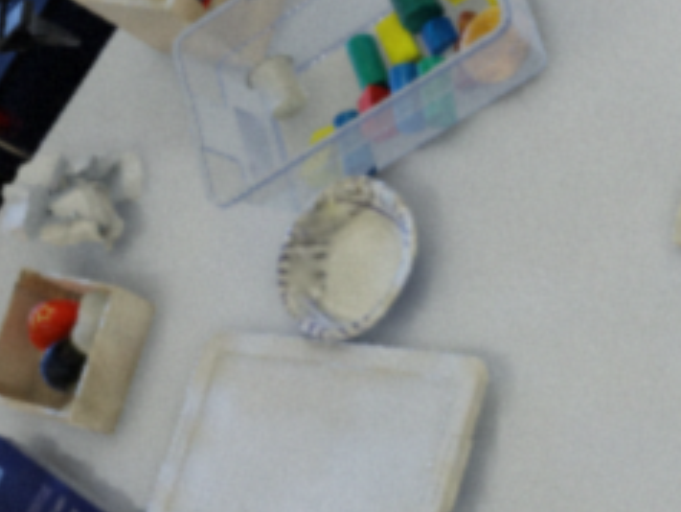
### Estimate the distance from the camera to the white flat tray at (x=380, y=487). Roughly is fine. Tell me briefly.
About 2.0 m.

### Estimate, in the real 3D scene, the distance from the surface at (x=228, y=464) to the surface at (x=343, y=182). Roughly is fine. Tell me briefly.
Looks like 0.3 m.

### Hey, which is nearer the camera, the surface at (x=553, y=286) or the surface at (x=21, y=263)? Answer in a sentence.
That would be the surface at (x=553, y=286).

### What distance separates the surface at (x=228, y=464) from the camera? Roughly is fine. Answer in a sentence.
The camera is 2.1 m from the surface at (x=228, y=464).

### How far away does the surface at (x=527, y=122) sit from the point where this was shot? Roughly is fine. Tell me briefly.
2.1 m or so.

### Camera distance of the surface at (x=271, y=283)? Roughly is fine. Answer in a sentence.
Its depth is about 2.2 m.

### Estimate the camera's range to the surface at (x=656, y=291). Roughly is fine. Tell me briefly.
1.9 m.

